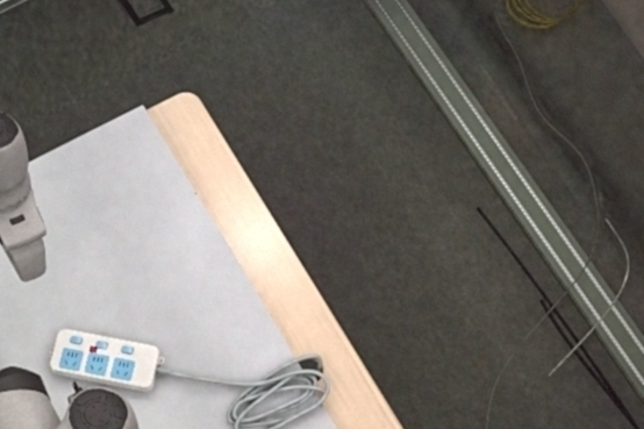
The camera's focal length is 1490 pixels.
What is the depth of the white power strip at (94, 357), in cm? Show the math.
Real size ≈ 18.8 cm
Opposite edges: (51, 349), (165, 371)
Apparent size = √((165 - 51)² + (371 - 349)²) = 116 px
Distance from the camera = focal length · real size / apparent size = 1490 · 18.8 / 116 = 241.5 cm
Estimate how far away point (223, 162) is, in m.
2.582
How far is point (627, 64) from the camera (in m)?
3.367
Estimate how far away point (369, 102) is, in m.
3.320
